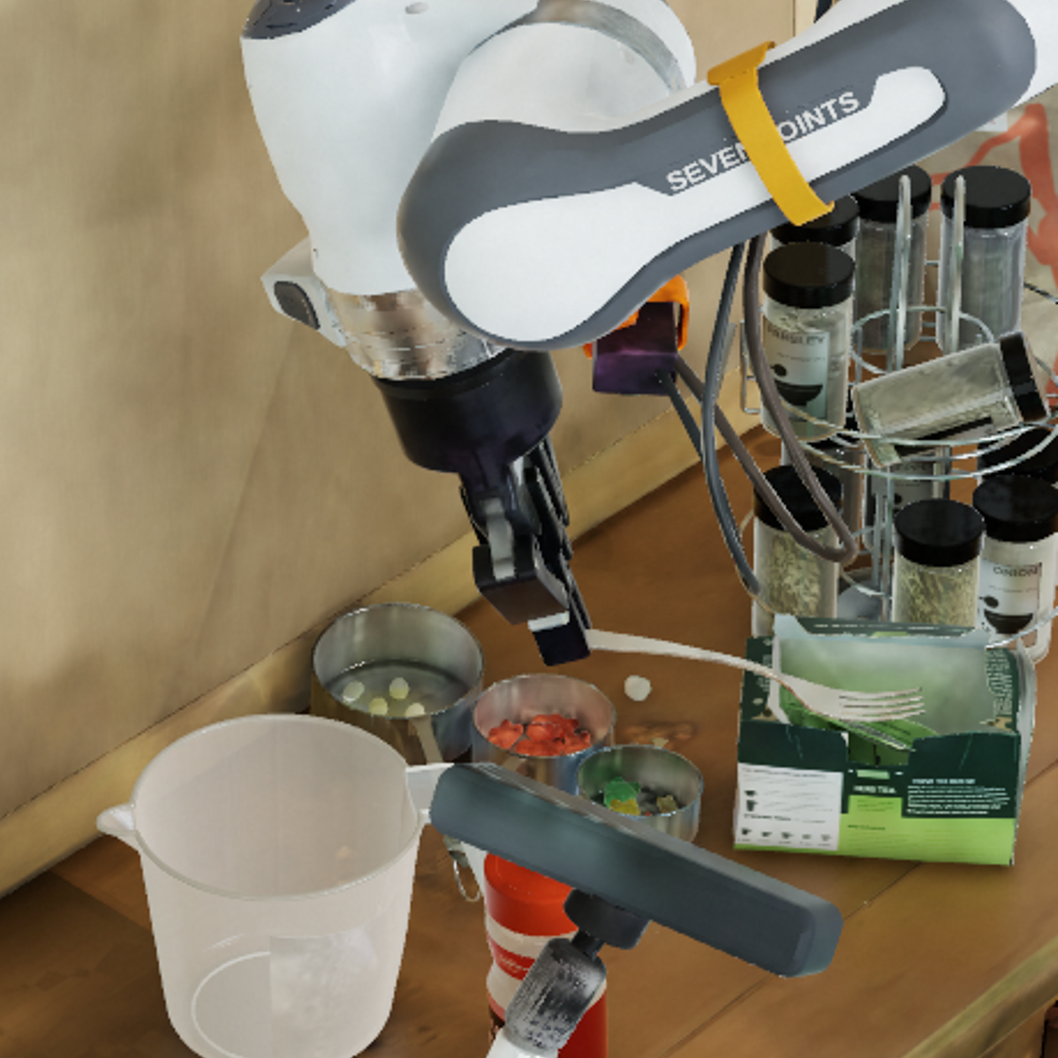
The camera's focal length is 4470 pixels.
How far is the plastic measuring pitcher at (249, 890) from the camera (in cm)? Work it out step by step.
Physical span ≈ 16.3 cm
Opposite edges: (207, 1057), (294, 715)
Span in pixels = √((294 - 207)² + (1057 - 715)²) = 353 px
Distance = focal length × physical span / span in pixels = 4470 × 16.3 / 353 = 206.4 cm
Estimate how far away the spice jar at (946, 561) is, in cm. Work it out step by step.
Physical span ≈ 4.2 cm
Opposite edges: (894, 558), (979, 564)
Span in pixels = √((979 - 894)² + (564 - 558)²) = 85 px
Distance = focal length × physical span / span in pixels = 4470 × 4.2 / 85 = 220.9 cm
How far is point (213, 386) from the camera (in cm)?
213.0
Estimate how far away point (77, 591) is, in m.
2.108
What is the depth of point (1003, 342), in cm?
215.2
